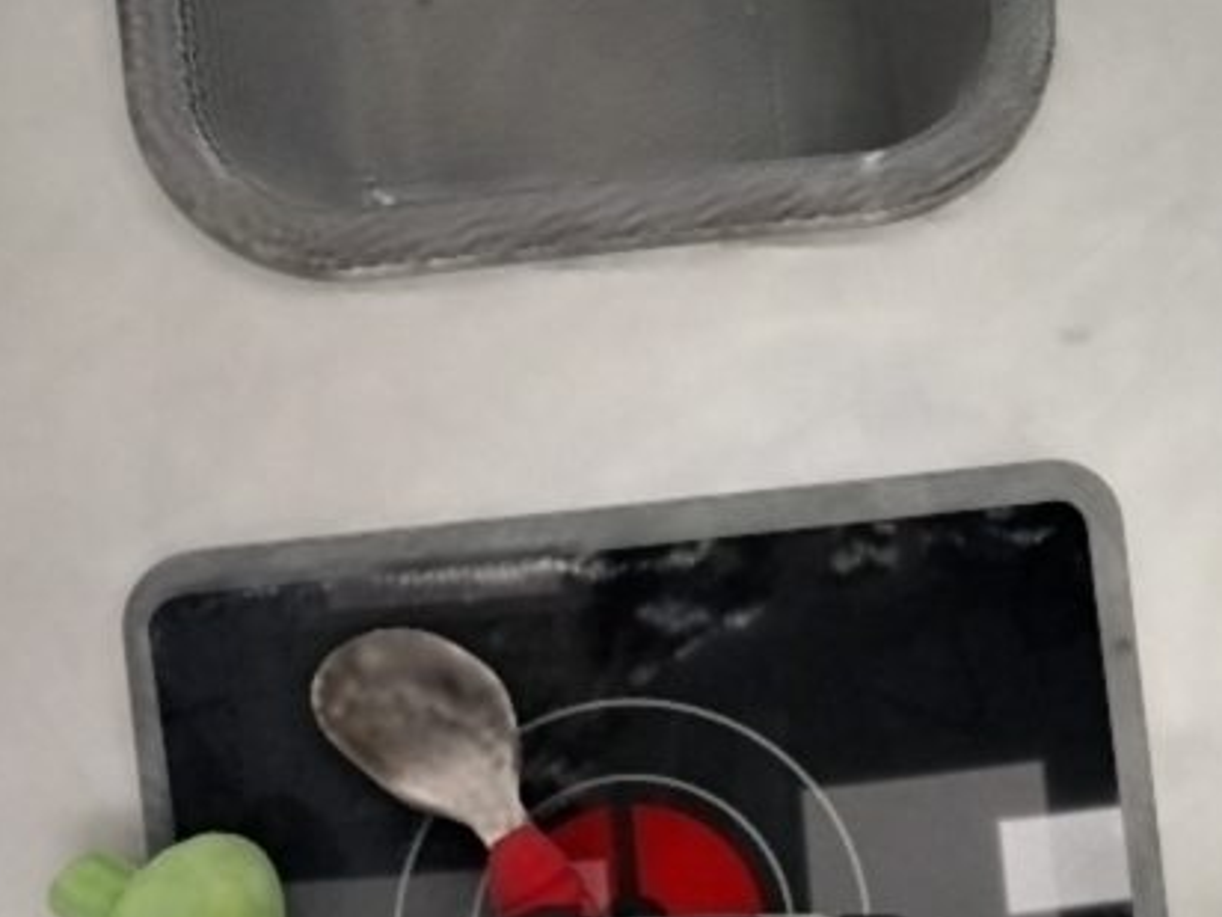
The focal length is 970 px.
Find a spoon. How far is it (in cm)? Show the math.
Location: (419, 737)
Edges: (349, 641), (596, 901)
Size in pixels = √((596 - 349)² + (901 - 641)²) = 359 px
Real size ≈ 6.5 cm
Distance = focal length · real size / size in pixels = 970 · 6.5 / 359 = 17.6 cm
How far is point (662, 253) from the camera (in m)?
0.190
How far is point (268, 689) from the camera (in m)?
0.186
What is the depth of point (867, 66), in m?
0.252
